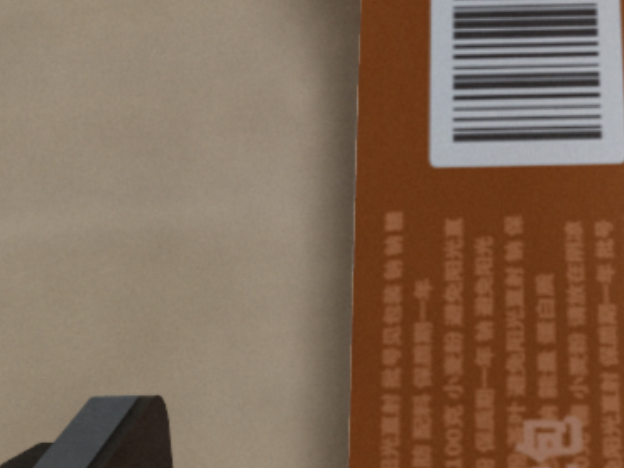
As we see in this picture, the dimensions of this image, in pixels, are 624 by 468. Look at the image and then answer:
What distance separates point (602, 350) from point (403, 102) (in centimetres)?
4.7

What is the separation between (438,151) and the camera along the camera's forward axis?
0.655 feet

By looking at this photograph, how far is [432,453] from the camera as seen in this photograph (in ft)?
0.609

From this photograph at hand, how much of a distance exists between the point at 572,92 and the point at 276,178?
75 mm

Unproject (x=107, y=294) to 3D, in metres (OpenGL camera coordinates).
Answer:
(-0.036, -0.011, -0.257)

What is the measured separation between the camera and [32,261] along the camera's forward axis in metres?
0.262

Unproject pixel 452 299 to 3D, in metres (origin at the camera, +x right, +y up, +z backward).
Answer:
(0.019, -0.009, -0.192)

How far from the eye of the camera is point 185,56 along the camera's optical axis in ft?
0.888

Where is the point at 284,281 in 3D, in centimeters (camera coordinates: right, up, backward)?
(-0.5, -0.8, -25.3)

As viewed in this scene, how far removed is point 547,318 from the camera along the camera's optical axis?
0.189m

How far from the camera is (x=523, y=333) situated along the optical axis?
0.189 m

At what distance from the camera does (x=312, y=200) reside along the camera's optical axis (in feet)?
0.844

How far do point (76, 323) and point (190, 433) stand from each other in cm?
2.9

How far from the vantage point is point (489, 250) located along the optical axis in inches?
7.62

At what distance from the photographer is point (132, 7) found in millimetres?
276
